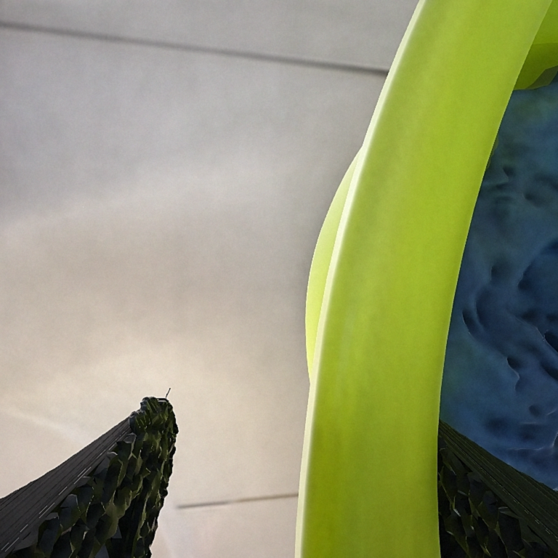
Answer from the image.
(1) How far is pixel column 73, row 67 displaced sideways from the gripper fingers? Reply in plain English.
Solution: 123 mm to the left to line up with pixel column 73, row 67.
(2) right shift needed to reach pixel column 196, row 349? Return a boolean.
Solution: False
(3) Checking alignment with pixel column 24, row 93: does the arm go left or right? Reply in plain English.
Solution: Hmm, left.
